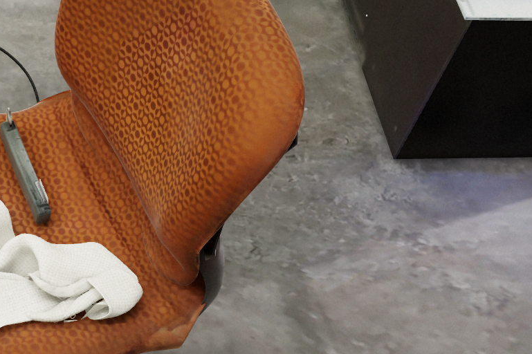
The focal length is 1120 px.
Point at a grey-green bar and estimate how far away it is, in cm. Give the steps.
Location: (10, 135)
Endpoints: (4, 121), (46, 221)
Span in pixels = √((46 − 4)² + (221 − 121)²) = 108 px
Physical span ≈ 18.2 cm
Distance from the camera = focal length × physical span ÷ span in pixels = 1120 × 18.2 ÷ 108 = 188.7 cm
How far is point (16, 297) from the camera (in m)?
1.658
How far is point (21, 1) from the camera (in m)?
2.770
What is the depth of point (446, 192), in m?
2.605
